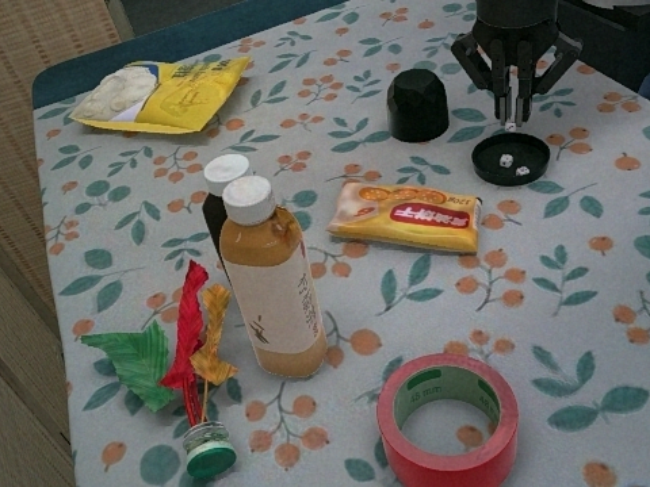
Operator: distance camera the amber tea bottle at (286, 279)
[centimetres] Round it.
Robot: 51
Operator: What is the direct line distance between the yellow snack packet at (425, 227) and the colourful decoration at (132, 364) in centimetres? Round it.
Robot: 31
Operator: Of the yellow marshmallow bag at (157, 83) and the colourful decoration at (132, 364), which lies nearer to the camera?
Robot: colourful decoration
